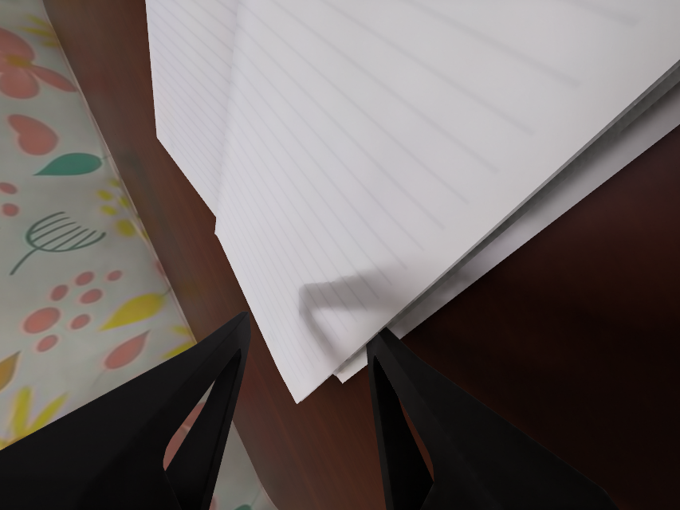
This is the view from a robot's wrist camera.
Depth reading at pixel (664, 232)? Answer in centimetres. 7.2 cm
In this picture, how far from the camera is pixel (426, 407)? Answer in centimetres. 6.1 cm
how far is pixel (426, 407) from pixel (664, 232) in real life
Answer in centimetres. 6.9 cm
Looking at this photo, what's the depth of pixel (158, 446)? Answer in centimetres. 5.0 cm
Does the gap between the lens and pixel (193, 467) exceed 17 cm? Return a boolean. false
